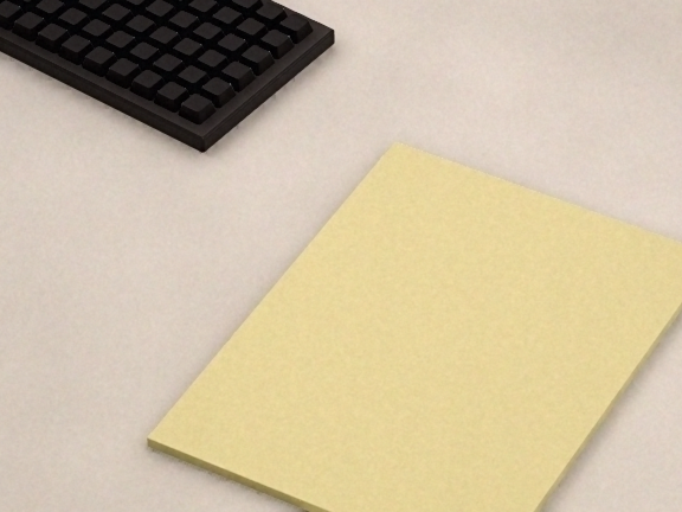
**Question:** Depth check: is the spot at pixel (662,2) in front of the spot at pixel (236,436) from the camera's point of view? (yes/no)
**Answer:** no

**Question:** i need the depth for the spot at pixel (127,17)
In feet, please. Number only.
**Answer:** 6.9

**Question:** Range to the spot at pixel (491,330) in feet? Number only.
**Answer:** 6.3

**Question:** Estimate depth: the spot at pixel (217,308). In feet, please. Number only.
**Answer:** 6.4

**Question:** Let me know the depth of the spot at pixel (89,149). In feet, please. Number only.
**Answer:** 6.7

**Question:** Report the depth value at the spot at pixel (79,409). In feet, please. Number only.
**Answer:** 6.2

